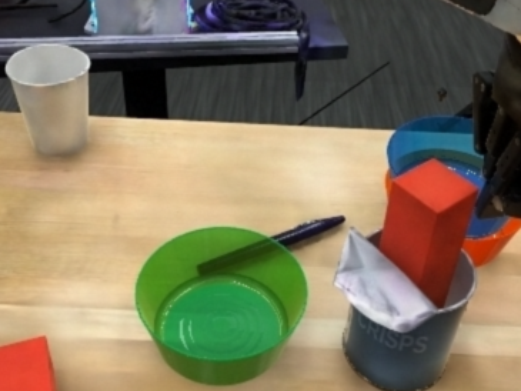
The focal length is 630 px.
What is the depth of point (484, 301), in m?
0.497
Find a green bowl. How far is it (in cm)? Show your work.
Location: (209, 268)
Opposite edges: (188, 232), (264, 372)
Span in the image = √((264 - 188)² + (372 - 232)²) = 159 px
True span ≈ 11.9 cm
Distance = focal length × true span / span in the image = 630 × 11.9 / 159 = 47.2 cm
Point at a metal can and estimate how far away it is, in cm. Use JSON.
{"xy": [390, 310], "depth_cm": 35.7}
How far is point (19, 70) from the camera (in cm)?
61.4
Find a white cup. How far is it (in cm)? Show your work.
Location: (52, 113)
Opposite edges: (47, 44), (47, 155)
Span in the image = 155 - 44 = 111 px
True span ≈ 11.1 cm
Distance = focal length × true span / span in the image = 630 × 11.1 / 111 = 63.0 cm
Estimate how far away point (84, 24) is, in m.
1.030
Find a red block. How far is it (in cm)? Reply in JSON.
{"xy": [431, 206], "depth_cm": 35.0}
